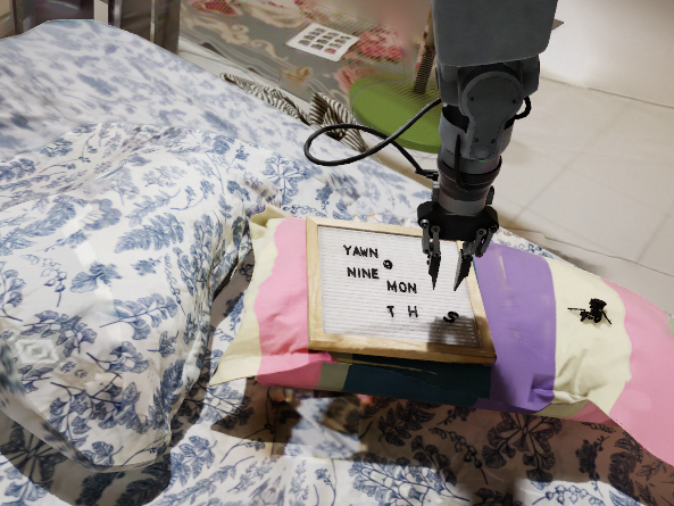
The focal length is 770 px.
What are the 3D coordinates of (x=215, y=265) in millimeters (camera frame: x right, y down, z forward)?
(-165, 17, 1047)

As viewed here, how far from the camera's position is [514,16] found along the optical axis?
0.59 metres

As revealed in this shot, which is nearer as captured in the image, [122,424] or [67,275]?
[122,424]

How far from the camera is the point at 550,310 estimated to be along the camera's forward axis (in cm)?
102.0

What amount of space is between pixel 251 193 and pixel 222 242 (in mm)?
127

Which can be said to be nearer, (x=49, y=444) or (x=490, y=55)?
(x=490, y=55)

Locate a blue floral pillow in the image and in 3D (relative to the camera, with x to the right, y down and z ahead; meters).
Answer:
(113, 343), at (-0.248, 0.101, 0.858)

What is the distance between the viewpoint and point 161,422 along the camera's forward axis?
852 millimetres

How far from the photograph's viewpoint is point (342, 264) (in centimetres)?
101.3

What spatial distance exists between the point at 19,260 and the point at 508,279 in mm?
628

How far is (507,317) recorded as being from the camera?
1011 mm

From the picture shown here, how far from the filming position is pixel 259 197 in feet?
3.84

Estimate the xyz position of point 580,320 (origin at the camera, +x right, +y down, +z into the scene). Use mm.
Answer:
(319, 88, 1015)

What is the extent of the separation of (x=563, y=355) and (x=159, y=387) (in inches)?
19.53

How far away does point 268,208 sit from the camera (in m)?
1.16

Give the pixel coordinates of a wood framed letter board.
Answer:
(330, 291)

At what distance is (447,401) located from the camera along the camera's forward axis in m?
1.00

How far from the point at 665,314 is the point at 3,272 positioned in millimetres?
865

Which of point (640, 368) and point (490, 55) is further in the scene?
point (640, 368)
